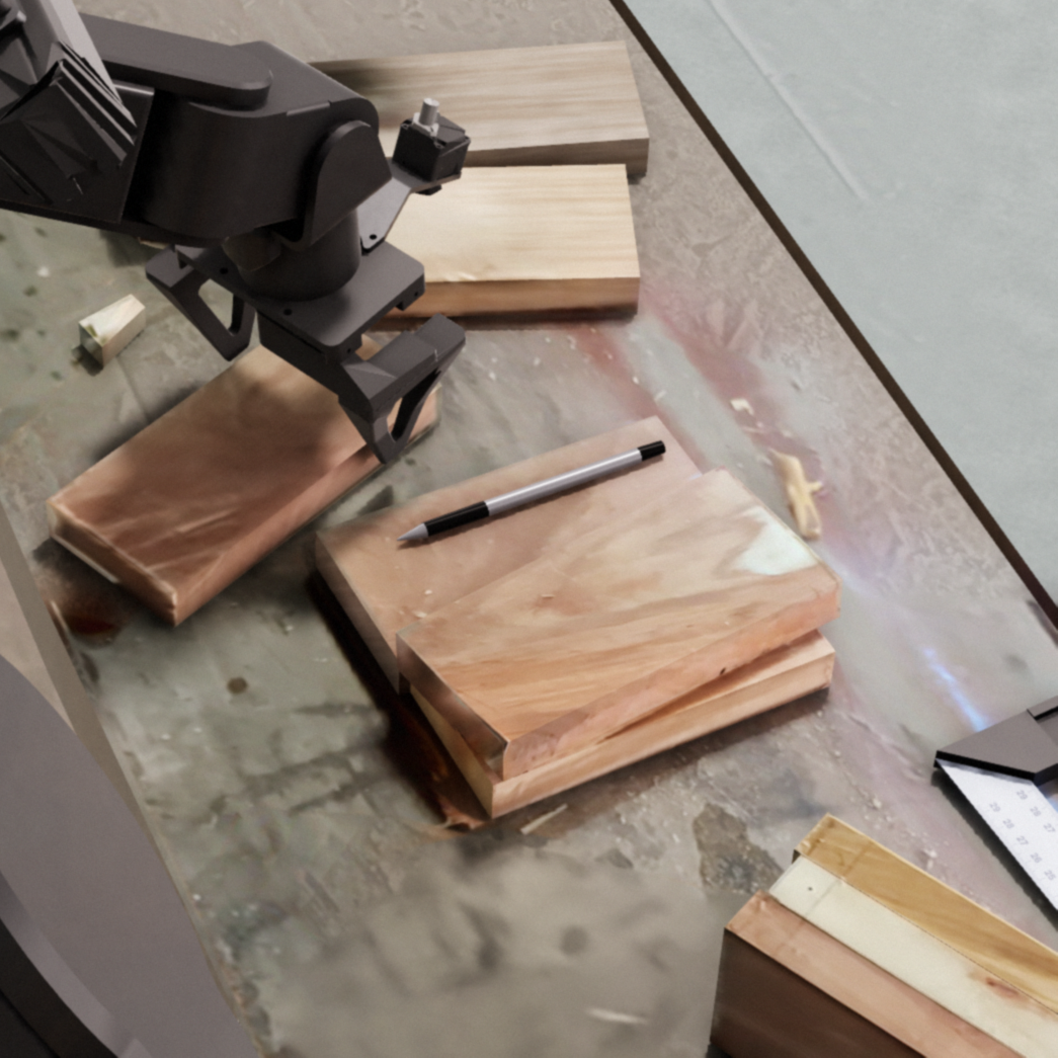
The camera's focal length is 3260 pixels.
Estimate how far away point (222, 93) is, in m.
1.35
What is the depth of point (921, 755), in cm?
143.5
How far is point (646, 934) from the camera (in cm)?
136.7
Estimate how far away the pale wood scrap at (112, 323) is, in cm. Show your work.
Real span ~ 3.5 cm
Endpoints: (86, 349), (137, 299)
Span in pixels = sqrt((137 - 86)**2 + (349 - 299)**2) = 71 px
Distance = focal length * real span / span in pixels = 3260 * 3.5 / 71 = 160.7 cm
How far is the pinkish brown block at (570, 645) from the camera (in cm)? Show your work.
Real span ~ 18.5 cm
Endpoints: (438, 712), (795, 533)
Span in pixels = sqrt((795 - 438)**2 + (712 - 533)**2) = 399 px
Distance = focal length * real span / span in pixels = 3260 * 18.5 / 399 = 151.2 cm
